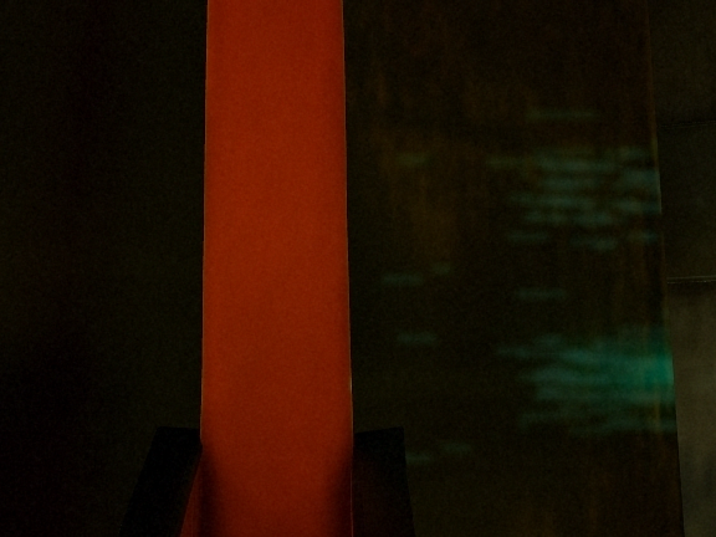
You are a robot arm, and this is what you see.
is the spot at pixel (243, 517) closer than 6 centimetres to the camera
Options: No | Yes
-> No
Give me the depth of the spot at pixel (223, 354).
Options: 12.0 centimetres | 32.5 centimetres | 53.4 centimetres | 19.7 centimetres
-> 12.0 centimetres
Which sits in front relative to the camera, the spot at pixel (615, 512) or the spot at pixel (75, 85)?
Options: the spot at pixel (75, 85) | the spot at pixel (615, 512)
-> the spot at pixel (75, 85)
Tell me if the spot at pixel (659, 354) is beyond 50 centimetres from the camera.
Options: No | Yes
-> No
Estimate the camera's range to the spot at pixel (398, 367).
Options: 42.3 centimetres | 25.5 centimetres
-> 25.5 centimetres
